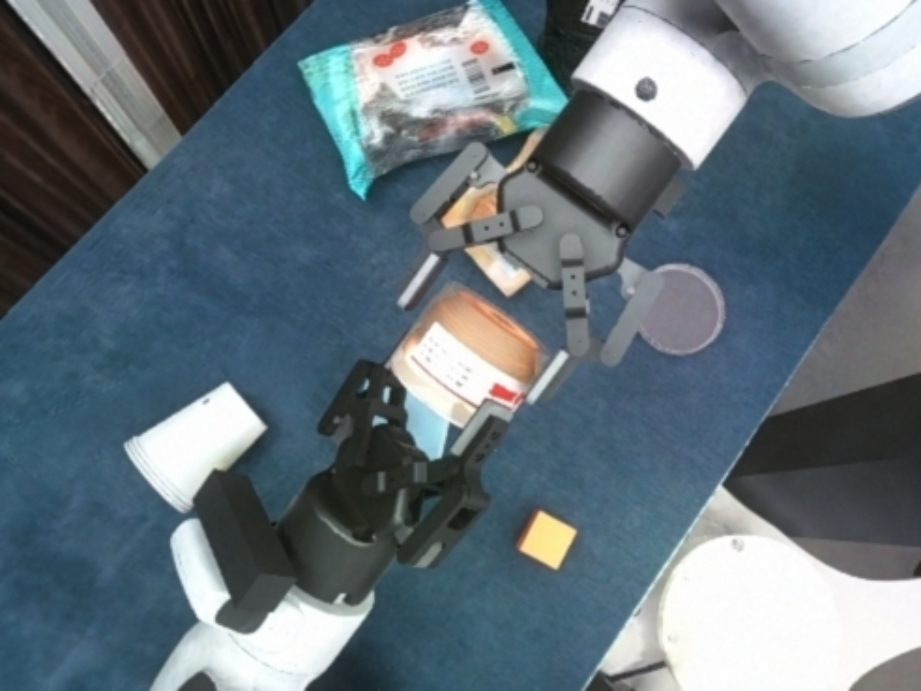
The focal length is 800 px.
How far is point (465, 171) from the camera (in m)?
0.46
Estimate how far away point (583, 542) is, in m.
0.69
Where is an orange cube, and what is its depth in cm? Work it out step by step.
Position in the image: (534, 542)
Opposite edges: (526, 528), (566, 550)
Size in the image = sqrt((566 - 526)^2 + (550 - 528)^2) = 46 px
True size: about 3.8 cm
Distance from the camera = focal length * true size / size in the image = 800 * 3.8 / 46 = 66.1 cm
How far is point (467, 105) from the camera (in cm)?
74.5
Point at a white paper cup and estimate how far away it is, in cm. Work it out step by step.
Position in the image: (180, 457)
Opposite edges: (176, 413), (229, 466)
Size in the image = sqrt((229 - 176)^2 + (466 - 413)^2) = 75 px
True size: about 5.9 cm
Distance from the camera = focal length * true size / size in the image = 800 * 5.9 / 75 = 62.9 cm
